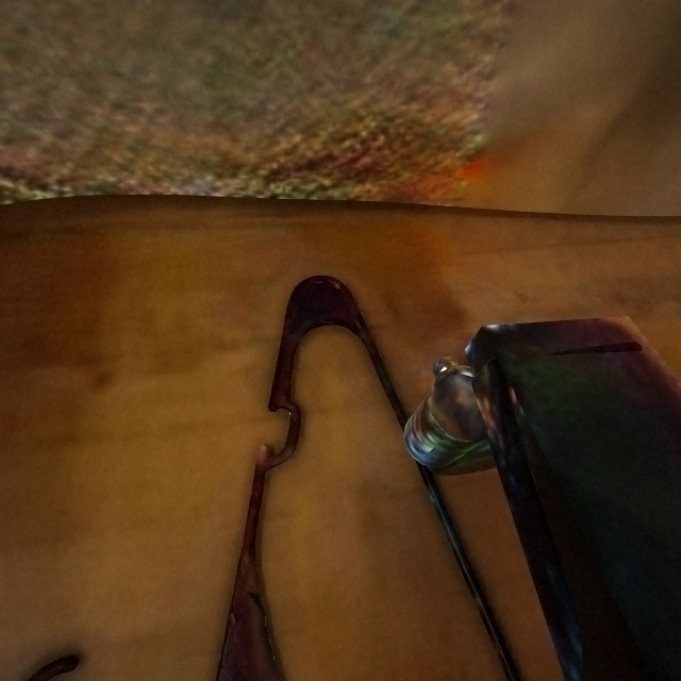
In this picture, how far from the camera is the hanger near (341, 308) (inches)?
Maybe 12.5 in.

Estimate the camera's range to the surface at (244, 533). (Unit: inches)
It's roughly 9.5 in from the lens.

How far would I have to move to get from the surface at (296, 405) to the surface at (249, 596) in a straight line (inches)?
Roughly 4.1 in in a straight line.

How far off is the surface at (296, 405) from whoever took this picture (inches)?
The depth is 10.9 in.

